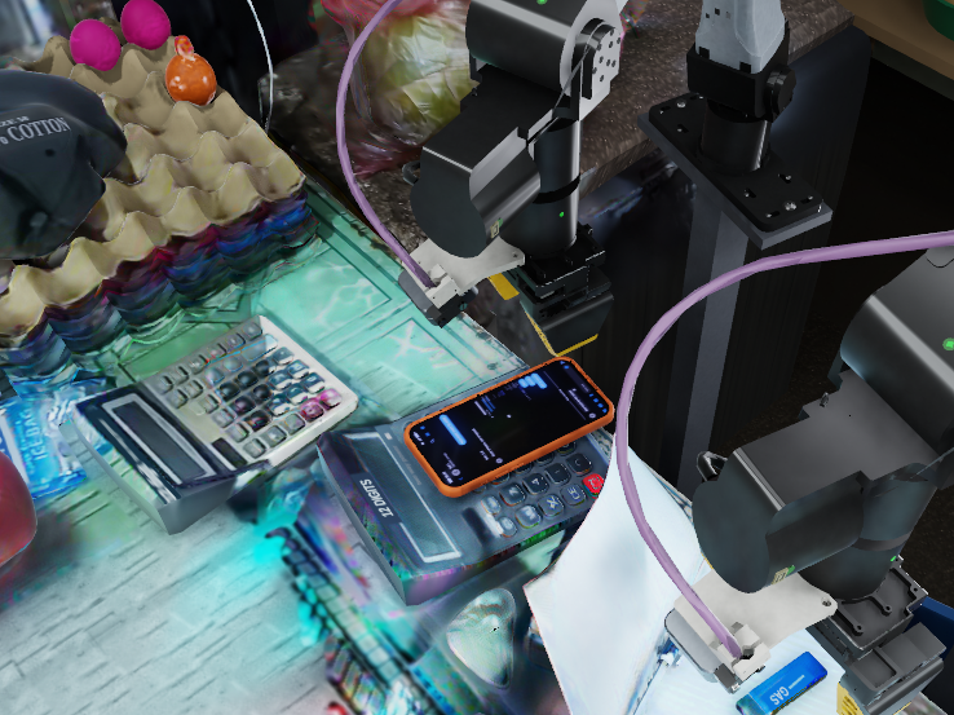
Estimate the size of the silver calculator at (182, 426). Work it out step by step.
Real size ≈ 19.2 cm
Edges: (111, 477), (298, 344)
Size in the image = √((298 − 111)² + (477 − 344)²) = 229 px
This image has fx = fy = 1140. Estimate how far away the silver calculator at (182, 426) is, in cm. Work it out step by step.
Depth = focal length × real size ÷ size in the image = 1140 × 19.2 ÷ 229 = 95.6 cm
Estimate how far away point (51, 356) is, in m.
0.942
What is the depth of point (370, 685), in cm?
79.4
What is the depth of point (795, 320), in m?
1.777
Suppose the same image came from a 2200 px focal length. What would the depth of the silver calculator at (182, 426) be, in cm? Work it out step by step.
Depth = focal length × real size ÷ size in the image = 2200 × 19.2 ÷ 229 = 184.5 cm
